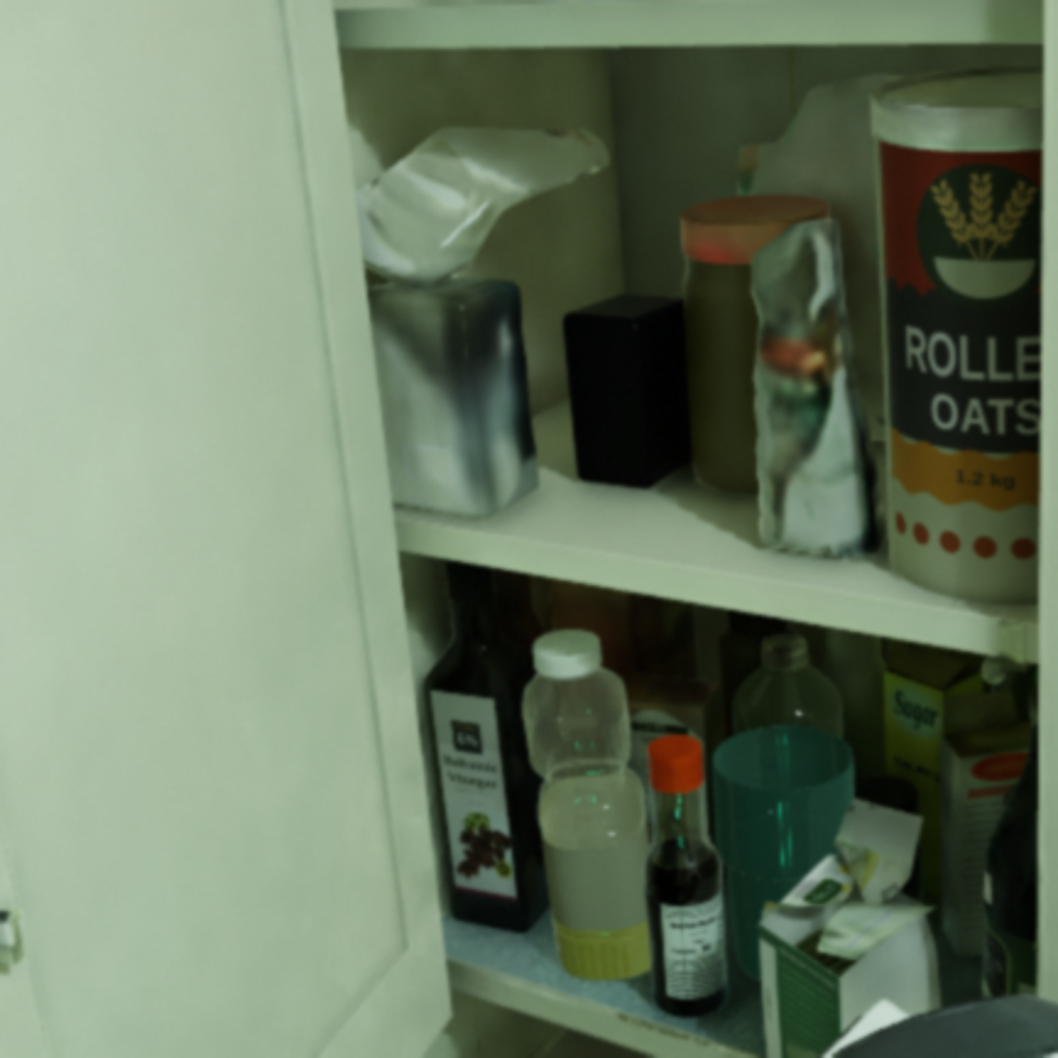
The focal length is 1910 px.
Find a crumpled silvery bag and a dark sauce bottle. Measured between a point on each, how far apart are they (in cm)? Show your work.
Crumpled silvery bag: at (814, 420), depth: about 96.6 cm
Dark sauce bottle: at (669, 895), depth: about 110.1 cm
Difference across the image: about 27.4 cm
Depth difference = 110.1 - 96.6 = 13.5 cm
Distance = sqrt(difference across the image^2 + depth difference^2) = sqrt(27.4^2 + 13.5^2) = 30.5 cm
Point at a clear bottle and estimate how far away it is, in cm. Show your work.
Position in the image: (613, 926)
Edges: (571, 675), (615, 979)
Size in the image = sqrt((615 - 571)^2 + (979 - 675)^2) = 307 px
Actual size: about 19.6 cm
Depth = focal length * actual size / size in the image = 1910 * 19.6 / 307 = 121.9 cm
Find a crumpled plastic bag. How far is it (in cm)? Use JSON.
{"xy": [402, 228], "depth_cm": 106.0}
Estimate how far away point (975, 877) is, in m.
1.150
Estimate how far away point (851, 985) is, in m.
0.993
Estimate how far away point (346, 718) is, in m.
1.052
